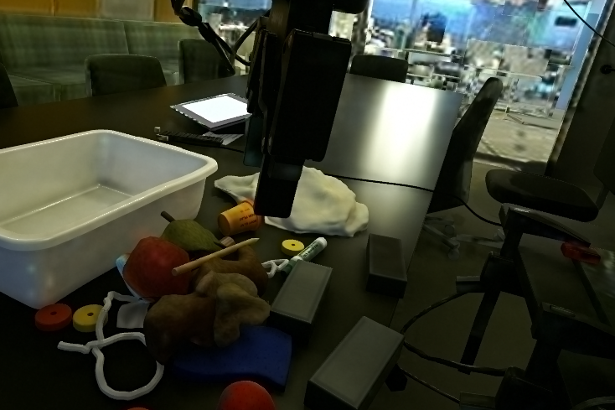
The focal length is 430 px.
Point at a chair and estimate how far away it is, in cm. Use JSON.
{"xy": [503, 195], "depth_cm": 198.9}
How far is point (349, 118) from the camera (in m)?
1.724
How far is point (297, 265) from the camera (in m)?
0.578
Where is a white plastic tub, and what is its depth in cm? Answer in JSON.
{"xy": [17, 238], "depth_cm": 42.0}
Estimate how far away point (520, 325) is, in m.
1.791
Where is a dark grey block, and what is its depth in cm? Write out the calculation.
Location: (297, 300)
Opposite edges: (279, 291), (321, 308)
Apparent size = sqrt((321 - 279)^2 + (308 - 291)^2) = 45 px
True size: about 5.7 cm
Distance from the camera = focal length * true size / apparent size = 430 * 5.7 / 45 = 54.5 cm
